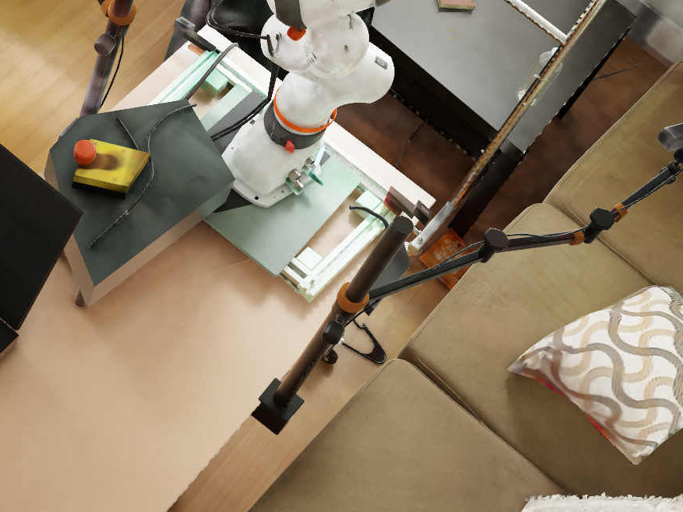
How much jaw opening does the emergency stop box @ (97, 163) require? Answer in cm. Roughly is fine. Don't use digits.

twelve centimetres

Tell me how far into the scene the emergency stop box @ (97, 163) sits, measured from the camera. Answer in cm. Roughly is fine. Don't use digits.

two hundred eighty-six centimetres

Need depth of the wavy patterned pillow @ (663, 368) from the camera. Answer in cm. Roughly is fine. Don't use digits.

three hundred twenty-four centimetres

